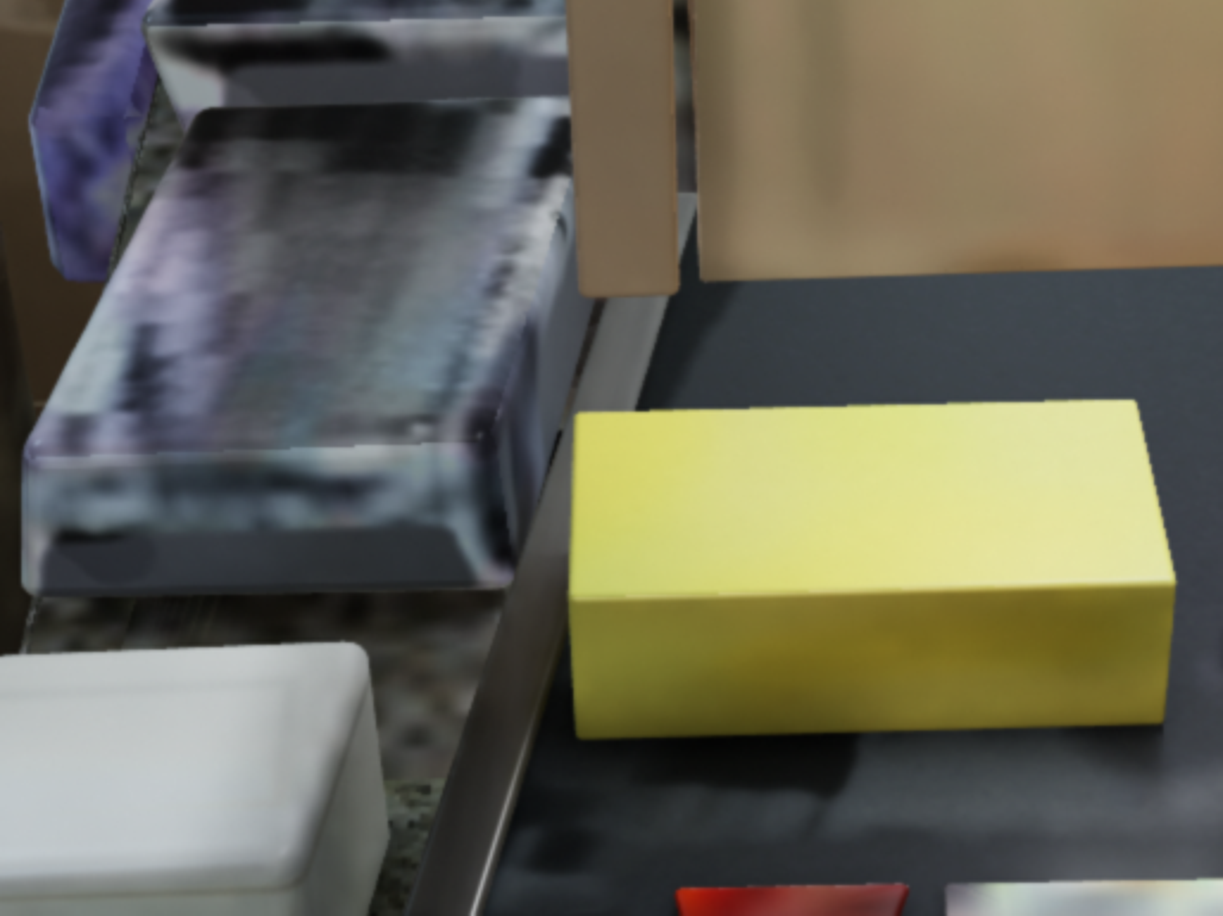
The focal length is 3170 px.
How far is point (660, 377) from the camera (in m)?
1.082
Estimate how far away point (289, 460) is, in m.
1.364
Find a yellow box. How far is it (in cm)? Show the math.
Position in the image: (681, 610)
Opposite edges: (569, 576), (1170, 561)
Apparent span = sqrt((1170 - 569)^2 + (576 - 561)^2) = 601 px
Actual span: about 17.2 cm
Depth = focal length * actual span / apparent span = 3170 * 17.2 / 601 = 90.7 cm
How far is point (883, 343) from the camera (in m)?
1.099
